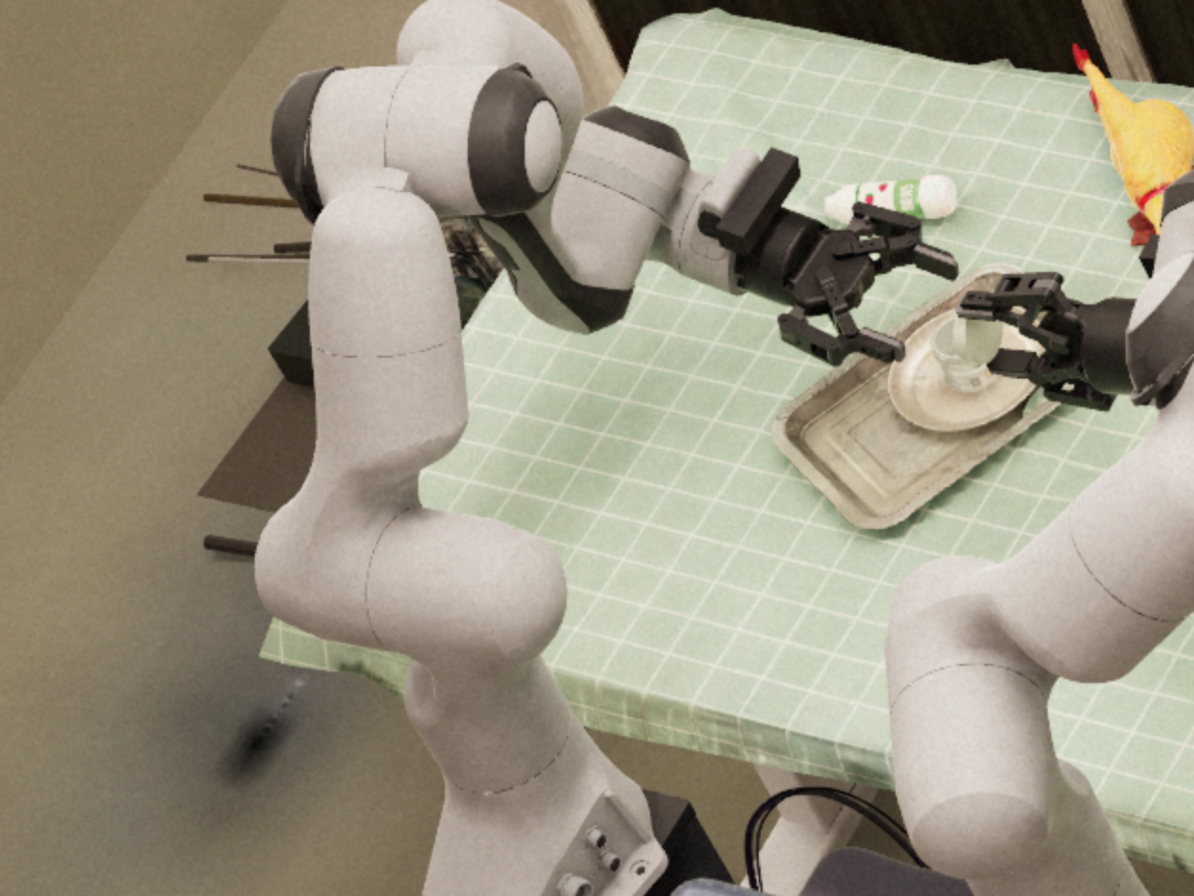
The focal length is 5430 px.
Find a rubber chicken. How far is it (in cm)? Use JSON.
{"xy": [1158, 153], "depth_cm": 448.1}
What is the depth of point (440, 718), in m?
4.08
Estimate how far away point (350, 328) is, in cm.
392.4
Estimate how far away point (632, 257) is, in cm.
434.5
